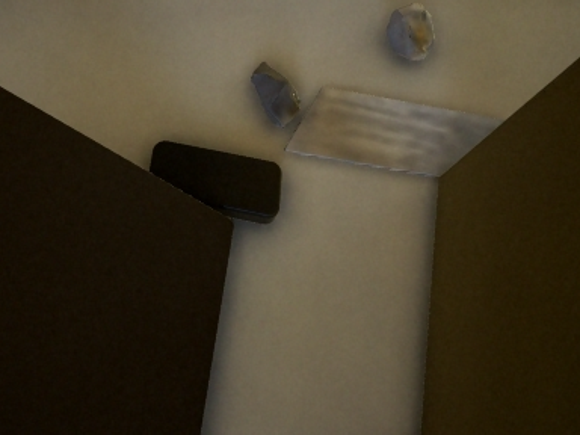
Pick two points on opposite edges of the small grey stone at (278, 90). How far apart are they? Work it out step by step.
True size ≈ 2.3 cm
Edge pixels: (261, 101), (291, 83)
Size in the image = √((291 - 261)² + (101 - 83)²) = 35 px
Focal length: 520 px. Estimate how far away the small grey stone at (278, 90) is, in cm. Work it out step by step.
Distance = focal length · true size / size in the image = 520 · 2.3 / 35 = 34.2 cm
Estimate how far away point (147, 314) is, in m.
0.256
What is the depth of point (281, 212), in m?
0.336
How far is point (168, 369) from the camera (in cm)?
25.9
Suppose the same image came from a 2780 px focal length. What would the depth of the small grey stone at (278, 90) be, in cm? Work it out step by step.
Distance = focal length · true size / size in the image = 2780 · 2.3 / 35 = 182.7 cm
